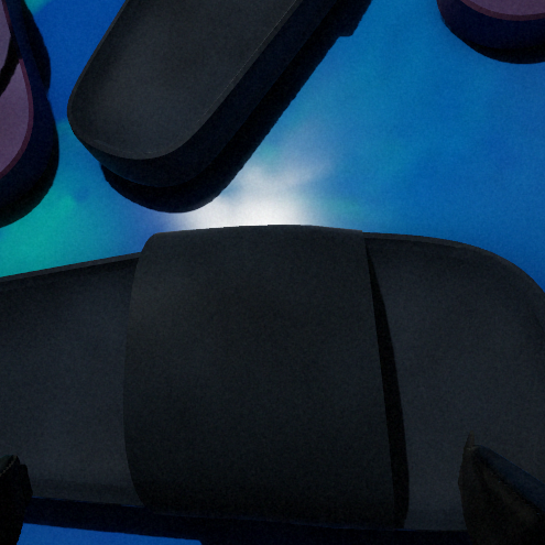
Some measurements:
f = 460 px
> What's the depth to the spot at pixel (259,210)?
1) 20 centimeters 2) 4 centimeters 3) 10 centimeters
1
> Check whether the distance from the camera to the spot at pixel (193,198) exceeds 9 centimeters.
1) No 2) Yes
2
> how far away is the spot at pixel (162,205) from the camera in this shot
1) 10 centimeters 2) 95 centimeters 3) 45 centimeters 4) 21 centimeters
4
